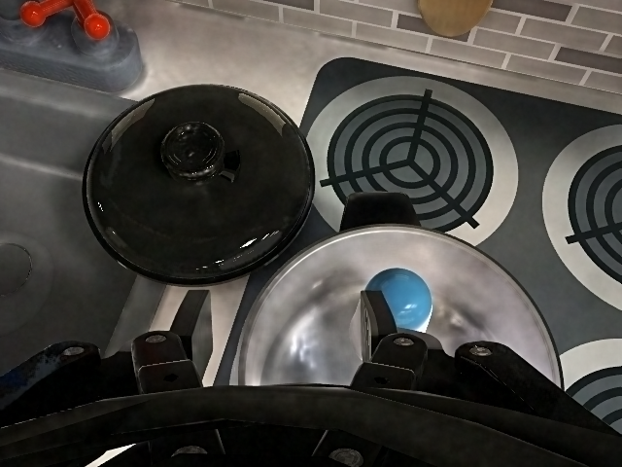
Input: how far between the red faucet handle near (34, 9) and the dark pot lid near (182, 158)
(Unit: mm)
Output: 105 mm
Input: Depth to the red faucet handle near (34, 9), please. (Unit: mm)
Output: 318 mm
Input: Next, the distance between pixel (292, 226) and pixel (468, 207). (Unit: mm)
Output: 95 mm
Input: what is distance of the dark pot lid near (182, 158) to the camera
(Unit: mm)
Output: 311 mm
Input: From the camera, how far is pixel (468, 207)? (Unit: mm)
Output: 340 mm
Input: Could you estimate how far pixel (310, 116) is from the camera? (Unit: mm)
Output: 366 mm
